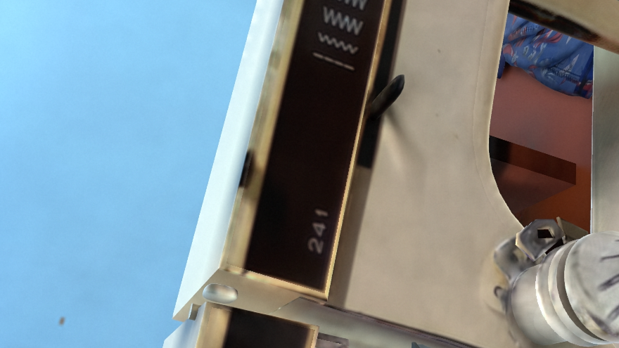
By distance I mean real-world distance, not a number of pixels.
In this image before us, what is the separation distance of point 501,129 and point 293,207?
0.470 meters

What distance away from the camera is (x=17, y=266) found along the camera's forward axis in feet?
1.902

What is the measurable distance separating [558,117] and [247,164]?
1.347 feet

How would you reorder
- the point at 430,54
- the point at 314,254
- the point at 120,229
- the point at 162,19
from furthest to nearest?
the point at 162,19, the point at 120,229, the point at 430,54, the point at 314,254

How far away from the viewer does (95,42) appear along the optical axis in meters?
0.667

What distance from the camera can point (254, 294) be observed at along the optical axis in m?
0.168

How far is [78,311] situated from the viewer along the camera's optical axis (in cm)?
58.3

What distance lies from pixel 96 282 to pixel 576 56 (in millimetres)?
438

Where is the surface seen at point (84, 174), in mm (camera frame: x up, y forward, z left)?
(-1, 622, 206)

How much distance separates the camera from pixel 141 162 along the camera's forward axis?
0.643 metres

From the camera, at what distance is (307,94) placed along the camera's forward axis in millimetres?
172

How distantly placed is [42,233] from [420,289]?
0.497m

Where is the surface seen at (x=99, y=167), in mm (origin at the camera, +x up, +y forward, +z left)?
(6, 629, 194)

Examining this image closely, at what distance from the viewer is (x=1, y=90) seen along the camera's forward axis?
2.046 ft

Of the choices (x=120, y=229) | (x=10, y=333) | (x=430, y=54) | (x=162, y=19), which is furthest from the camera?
(x=162, y=19)

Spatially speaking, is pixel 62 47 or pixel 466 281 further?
pixel 62 47

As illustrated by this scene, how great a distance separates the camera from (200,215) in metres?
0.233

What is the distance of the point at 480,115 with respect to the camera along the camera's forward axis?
19.7 centimetres

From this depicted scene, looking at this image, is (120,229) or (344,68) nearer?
(344,68)

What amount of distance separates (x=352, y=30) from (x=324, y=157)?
0.038m

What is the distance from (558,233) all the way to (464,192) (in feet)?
0.087

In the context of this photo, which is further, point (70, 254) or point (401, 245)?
point (70, 254)

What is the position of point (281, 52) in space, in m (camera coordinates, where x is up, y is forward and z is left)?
(0.031, 0.172, 0.007)
